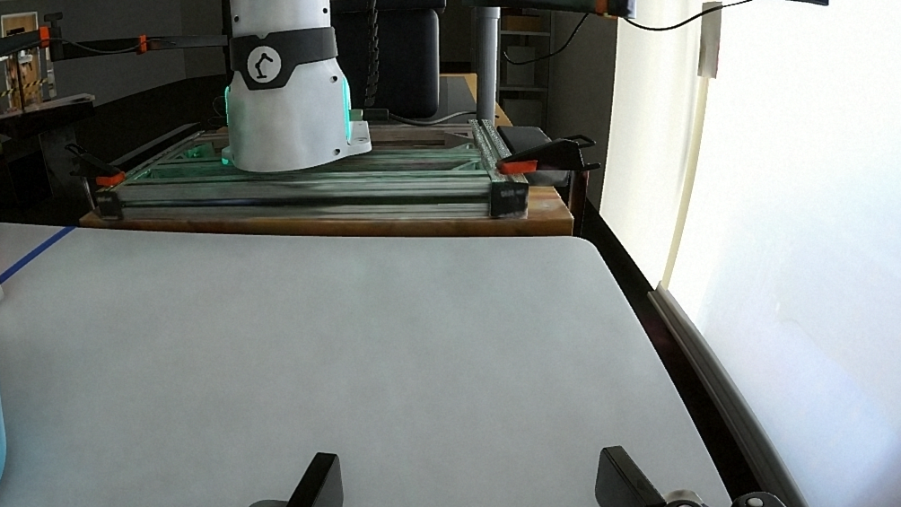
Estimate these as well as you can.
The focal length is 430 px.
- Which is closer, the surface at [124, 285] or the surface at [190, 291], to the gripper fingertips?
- The surface at [190, 291].
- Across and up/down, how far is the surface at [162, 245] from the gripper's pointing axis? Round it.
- 30 cm to the left; 5 cm up.
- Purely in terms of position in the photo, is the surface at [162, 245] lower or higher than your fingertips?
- Higher.
